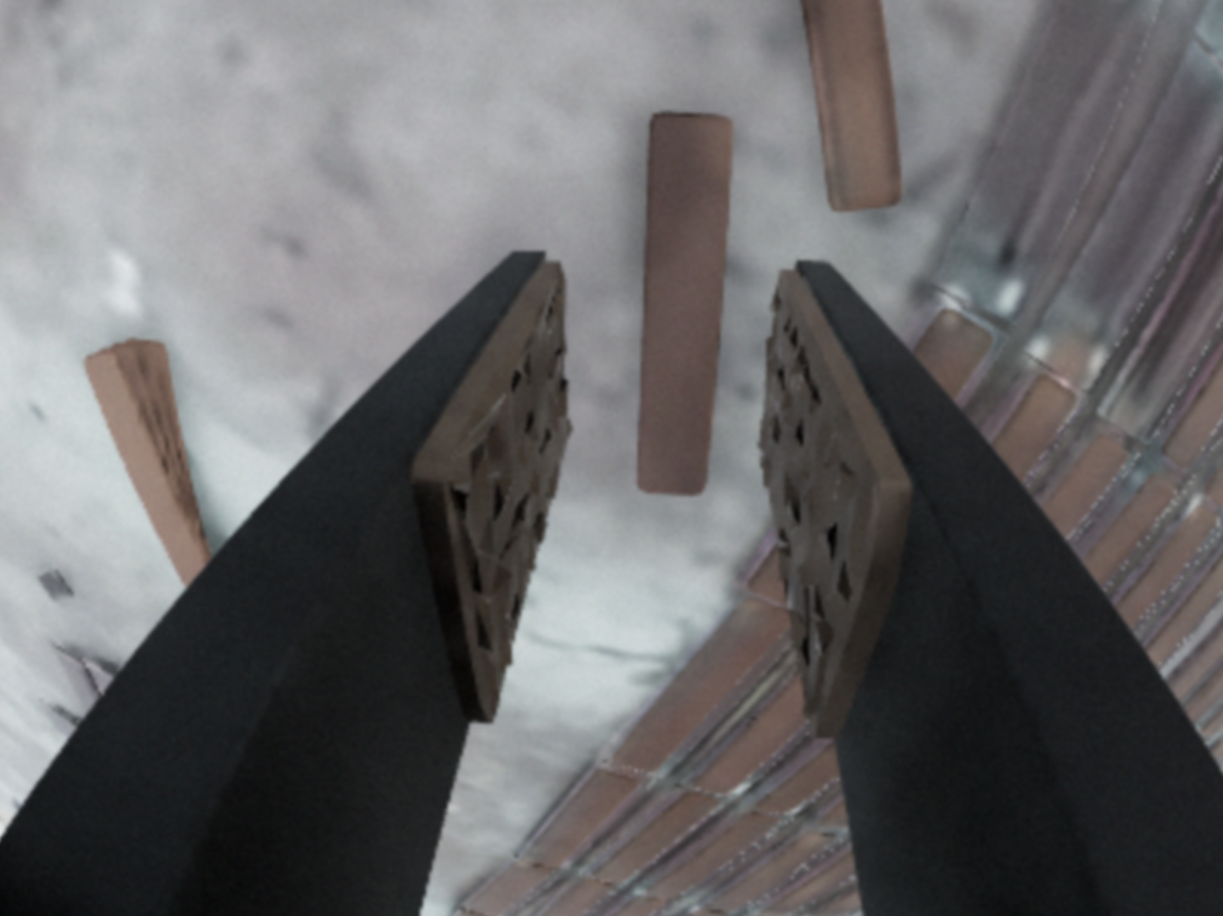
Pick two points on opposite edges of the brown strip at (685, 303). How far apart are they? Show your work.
Actual size ≈ 1.2 cm
Endpoints: (644, 302), (723, 305)
Size in the image = √((723 - 644)² + (305 - 302)²) = 79 px
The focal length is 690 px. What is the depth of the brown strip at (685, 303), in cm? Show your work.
Depth = focal length · actual size / size in the image = 690 · 1.2 / 79 = 10.5 cm
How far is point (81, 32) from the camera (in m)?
0.087
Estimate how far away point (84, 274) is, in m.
0.109
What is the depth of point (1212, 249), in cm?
9.8
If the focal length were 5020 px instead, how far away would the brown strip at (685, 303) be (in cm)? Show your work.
Depth = focal length · actual size / size in the image = 5020 · 1.2 / 79 = 76.3 cm
